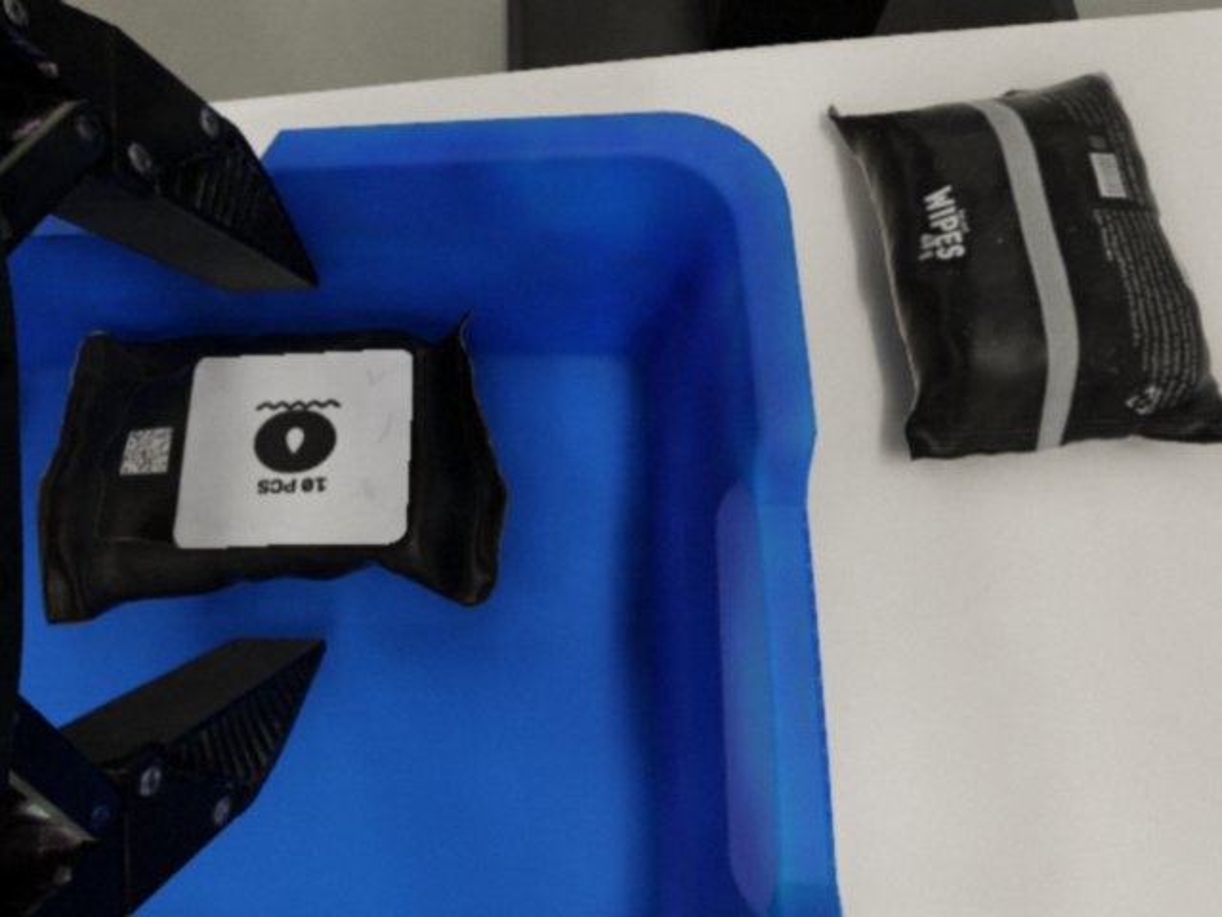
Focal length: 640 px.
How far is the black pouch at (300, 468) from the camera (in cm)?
18.5
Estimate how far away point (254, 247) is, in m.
0.142
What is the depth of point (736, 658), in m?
0.121
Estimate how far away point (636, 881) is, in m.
0.174
